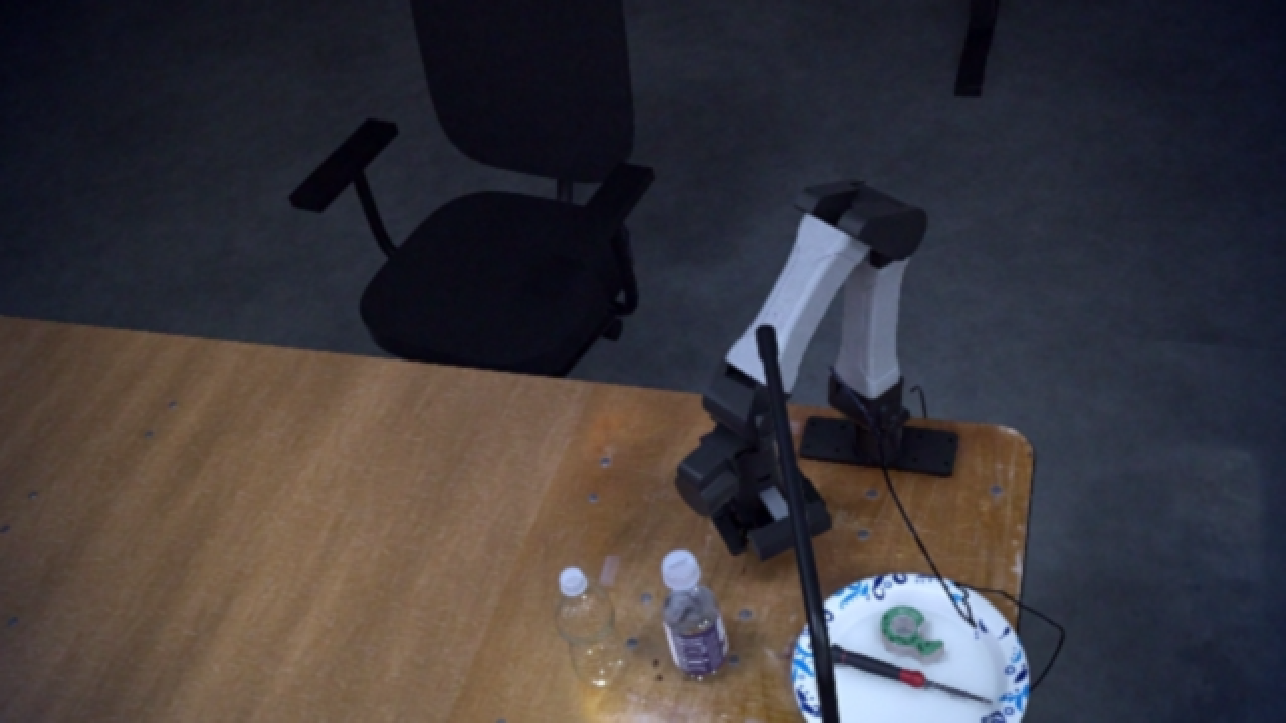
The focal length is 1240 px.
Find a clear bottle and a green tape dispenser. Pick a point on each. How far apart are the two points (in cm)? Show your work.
Clear bottle: pixel (587, 609), depth ≈ 134.0 cm
Green tape dispenser: pixel (917, 641), depth ≈ 139.4 cm
Difference in the image plane ≈ 37.0 cm
Depth difference = 139.4 − 134.0 = 5.4 cm
Distance = √(difference in the image plane² + depth difference²) = √(37.0² + 5.4²) = 37.4 cm
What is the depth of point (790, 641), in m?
1.450
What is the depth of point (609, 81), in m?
2.263
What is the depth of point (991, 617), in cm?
140.6
